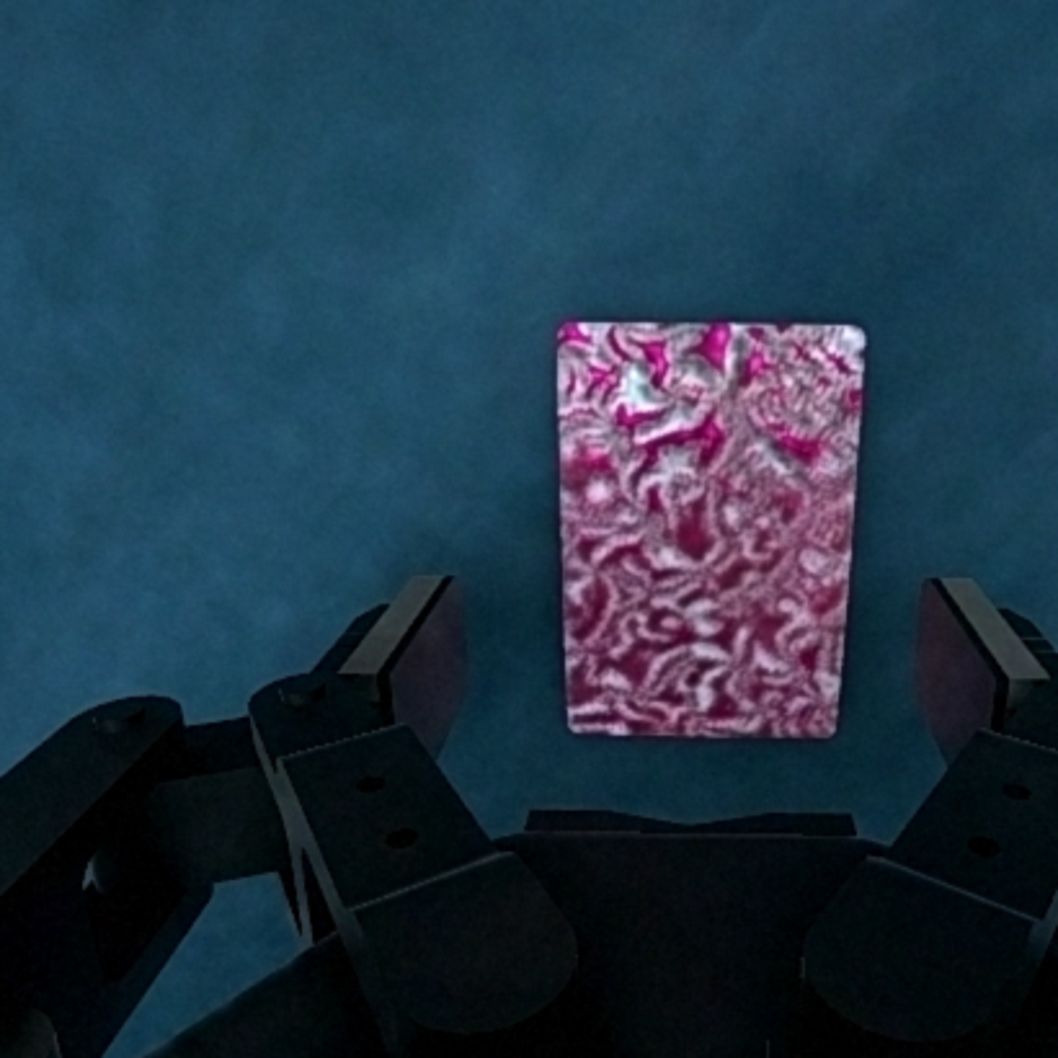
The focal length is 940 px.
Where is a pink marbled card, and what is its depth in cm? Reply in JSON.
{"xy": [656, 512], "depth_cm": 17.8}
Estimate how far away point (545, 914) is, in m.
0.064
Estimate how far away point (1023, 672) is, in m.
0.115
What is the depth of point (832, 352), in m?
0.170
